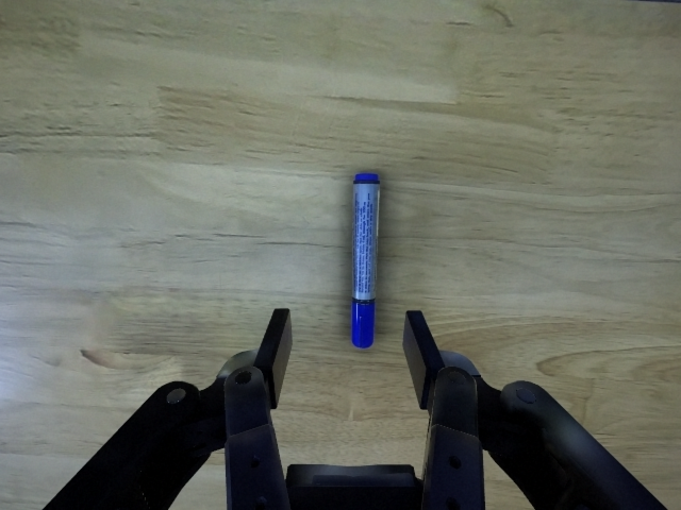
(1) How far is the blue marker pen at pixel 361,197 beyond where the jaws currently end, along the gripper axis? Report lengths in inches. Leave out the unit.
Solution: 3.3
(2) If I want the jaws centered on pixel 381,192 vertically in the wrist view, how far up or down do I go? Report lengths in inches. Leave out the unit. Use signs: + is down.
Solution: -1.5
(3) How far are the pincers' tips from pixel 312,17? Report lengths in inches. Leave out the unit.
Solution: 7.9
